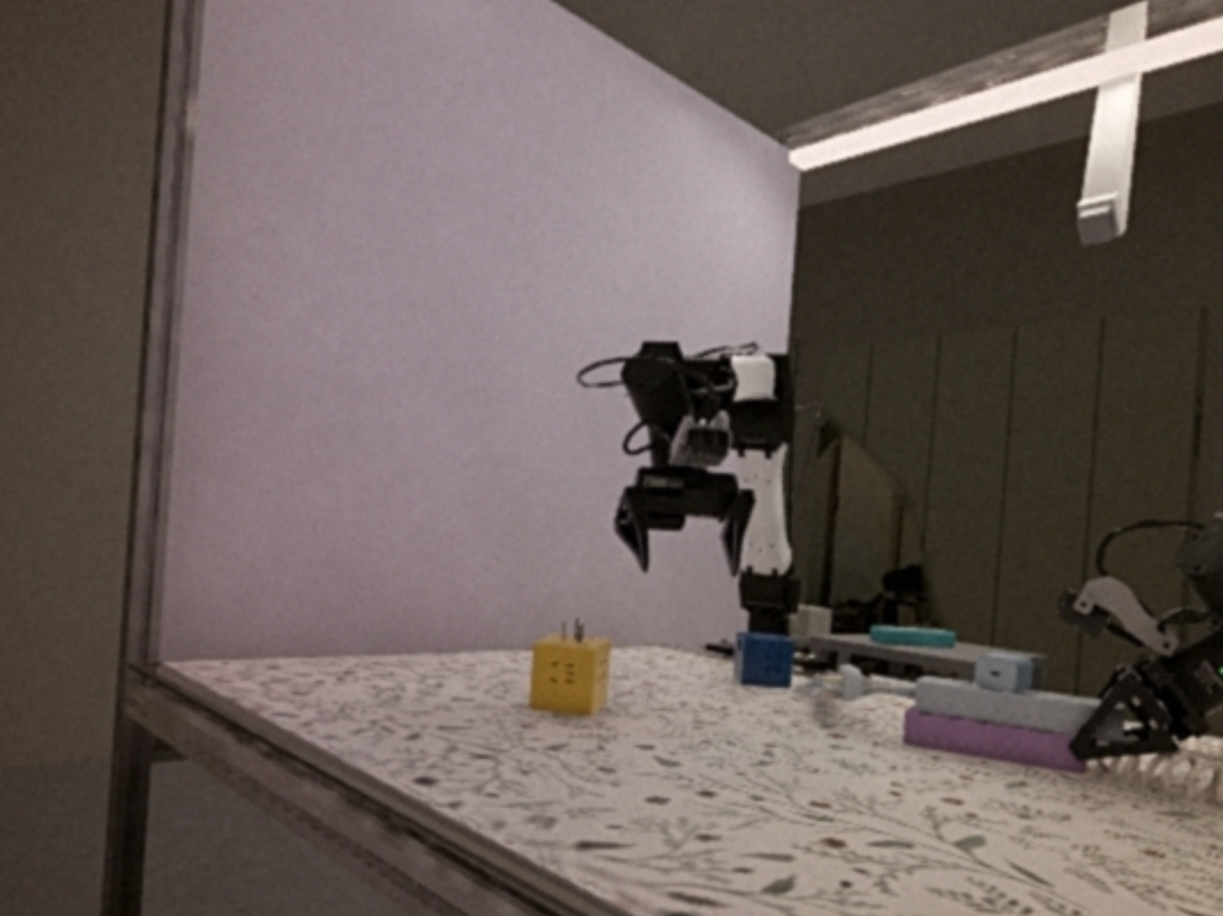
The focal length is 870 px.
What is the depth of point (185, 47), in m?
0.917
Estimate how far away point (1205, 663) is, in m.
0.687
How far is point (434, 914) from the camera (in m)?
0.453
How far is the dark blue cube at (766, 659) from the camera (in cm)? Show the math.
Real size ≈ 7.3 cm
Endpoints: (734, 659), (793, 659)
Apparent size = 793 - 734 = 59 px
Distance from the camera = focal length · real size / apparent size = 870 · 7.3 / 59 = 107.6 cm
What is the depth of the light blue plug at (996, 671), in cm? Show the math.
Real size ≈ 4.7 cm
Endpoints: (976, 668), (1031, 676)
Apparent size = √((1031 - 976)² + (676 - 668)²) = 56 px
Distance from the camera = focal length · real size / apparent size = 870 · 4.7 / 56 = 73.0 cm
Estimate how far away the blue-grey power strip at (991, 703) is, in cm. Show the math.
Real size ≈ 16.3 cm
Endpoints: (898, 690), (1089, 717)
Apparent size = √((1089 - 898)² + (717 - 690)²) = 193 px
Distance from the camera = focal length · real size / apparent size = 870 · 16.3 / 193 = 73.5 cm
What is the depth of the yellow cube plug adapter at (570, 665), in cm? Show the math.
Real size ≈ 7.3 cm
Endpoints: (567, 712), (573, 634)
Apparent size = √((573 - 567)² + (712 - 634)²) = 78 px
Distance from the camera = focal length · real size / apparent size = 870 · 7.3 / 78 = 81.4 cm
